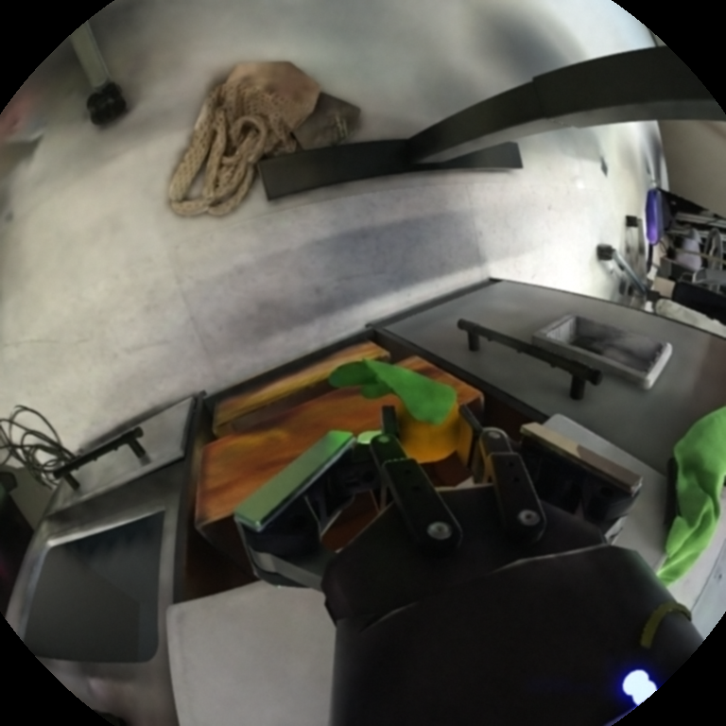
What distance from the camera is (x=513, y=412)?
0.265 meters

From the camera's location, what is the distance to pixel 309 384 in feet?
1.409

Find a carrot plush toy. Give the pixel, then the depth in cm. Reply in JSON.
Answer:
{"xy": [431, 416], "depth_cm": 13.2}

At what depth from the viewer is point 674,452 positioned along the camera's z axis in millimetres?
122

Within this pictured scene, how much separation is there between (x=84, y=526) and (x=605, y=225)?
5.289ft

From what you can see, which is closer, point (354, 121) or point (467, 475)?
point (467, 475)

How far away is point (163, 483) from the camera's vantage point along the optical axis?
287 mm

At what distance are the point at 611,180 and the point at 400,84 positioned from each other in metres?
1.018

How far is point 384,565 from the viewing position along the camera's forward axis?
0.062m

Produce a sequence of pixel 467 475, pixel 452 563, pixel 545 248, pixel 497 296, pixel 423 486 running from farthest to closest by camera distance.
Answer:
pixel 545 248
pixel 497 296
pixel 467 475
pixel 423 486
pixel 452 563

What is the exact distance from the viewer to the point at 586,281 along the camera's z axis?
2.805 feet

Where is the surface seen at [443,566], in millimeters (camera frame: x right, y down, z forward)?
(20, 49, 60)

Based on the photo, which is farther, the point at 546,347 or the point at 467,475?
the point at 467,475

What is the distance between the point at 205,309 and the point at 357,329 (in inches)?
11.17

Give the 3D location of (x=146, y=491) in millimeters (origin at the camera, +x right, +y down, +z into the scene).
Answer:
(-260, 154, 278)

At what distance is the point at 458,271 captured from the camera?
2.057 feet

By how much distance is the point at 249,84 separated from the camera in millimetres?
318

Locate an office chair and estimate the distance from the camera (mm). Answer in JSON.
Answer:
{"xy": [642, 290], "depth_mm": 858}

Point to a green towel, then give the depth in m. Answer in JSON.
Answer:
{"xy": [695, 452], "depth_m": 0.109}

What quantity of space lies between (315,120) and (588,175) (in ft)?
3.179
